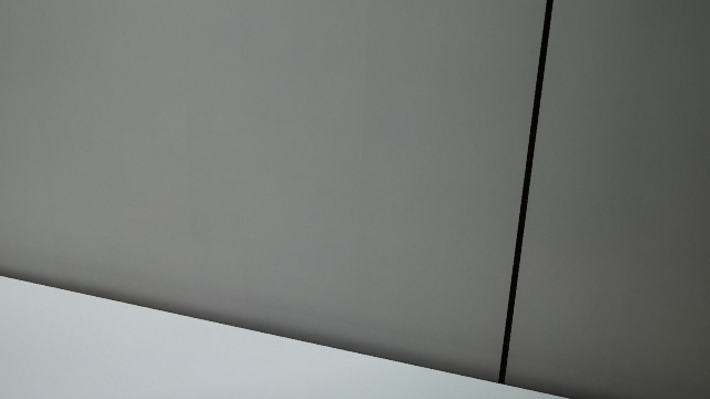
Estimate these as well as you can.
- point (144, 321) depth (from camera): 63 cm
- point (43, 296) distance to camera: 67 cm
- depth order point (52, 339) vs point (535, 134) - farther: point (52, 339)
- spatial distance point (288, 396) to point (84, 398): 15 cm
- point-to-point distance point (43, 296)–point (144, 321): 11 cm
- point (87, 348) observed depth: 59 cm
